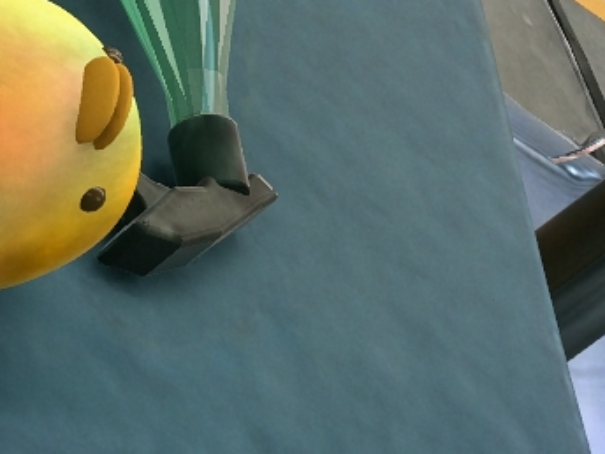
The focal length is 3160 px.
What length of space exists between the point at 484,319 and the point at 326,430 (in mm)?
149

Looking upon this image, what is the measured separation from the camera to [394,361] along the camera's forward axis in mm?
1116

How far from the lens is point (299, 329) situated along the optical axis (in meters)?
1.08

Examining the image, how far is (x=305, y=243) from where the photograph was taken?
1118 mm

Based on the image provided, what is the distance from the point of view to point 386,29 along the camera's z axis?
127.2cm

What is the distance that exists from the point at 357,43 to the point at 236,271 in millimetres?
199

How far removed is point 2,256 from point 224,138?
180 millimetres

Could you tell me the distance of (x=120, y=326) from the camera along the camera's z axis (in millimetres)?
998

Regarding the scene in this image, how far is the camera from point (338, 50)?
1.23 m

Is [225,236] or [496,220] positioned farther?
[496,220]

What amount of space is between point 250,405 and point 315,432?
0.03m

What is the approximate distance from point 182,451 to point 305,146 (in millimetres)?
208

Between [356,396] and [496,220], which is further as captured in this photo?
[496,220]

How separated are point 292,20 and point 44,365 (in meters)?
0.30

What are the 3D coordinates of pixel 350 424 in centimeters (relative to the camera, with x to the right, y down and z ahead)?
(1.6, 6.7, 106.8)

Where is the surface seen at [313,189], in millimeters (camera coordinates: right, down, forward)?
(4, -14, 1147)

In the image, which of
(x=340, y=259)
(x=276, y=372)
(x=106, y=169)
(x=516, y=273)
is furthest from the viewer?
(x=516, y=273)

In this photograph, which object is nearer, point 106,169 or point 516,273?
point 106,169

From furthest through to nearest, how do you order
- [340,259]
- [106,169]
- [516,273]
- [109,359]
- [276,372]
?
1. [516,273]
2. [340,259]
3. [276,372]
4. [109,359]
5. [106,169]

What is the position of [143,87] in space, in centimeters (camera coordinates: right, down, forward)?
(-5.5, -4.9, 109.9)

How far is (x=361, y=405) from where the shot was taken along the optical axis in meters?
1.08

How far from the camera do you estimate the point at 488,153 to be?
4.177 feet

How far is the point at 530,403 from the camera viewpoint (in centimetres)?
117.3
